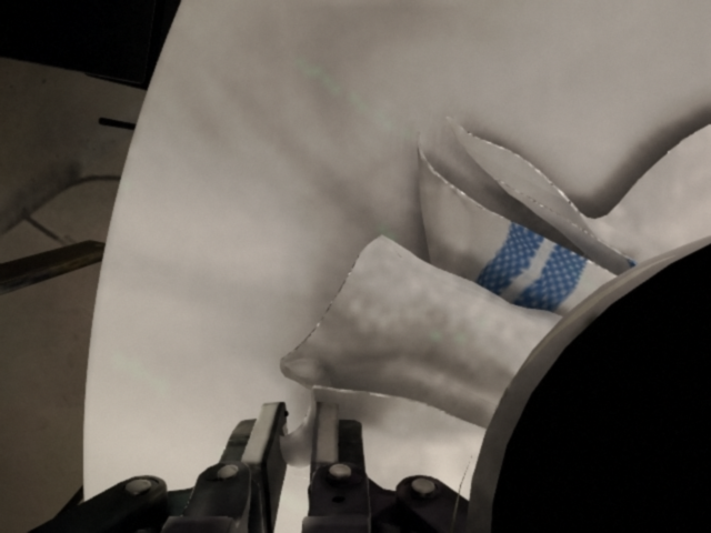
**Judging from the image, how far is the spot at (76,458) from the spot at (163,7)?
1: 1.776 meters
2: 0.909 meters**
2: 0.909 meters

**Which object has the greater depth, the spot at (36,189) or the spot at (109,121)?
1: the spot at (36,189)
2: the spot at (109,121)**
1: the spot at (36,189)

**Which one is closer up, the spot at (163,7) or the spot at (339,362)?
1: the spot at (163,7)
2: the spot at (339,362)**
2: the spot at (339,362)

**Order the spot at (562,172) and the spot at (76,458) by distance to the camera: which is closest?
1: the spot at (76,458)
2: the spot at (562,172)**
2: the spot at (562,172)

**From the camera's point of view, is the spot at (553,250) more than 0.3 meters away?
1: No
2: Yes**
1: No

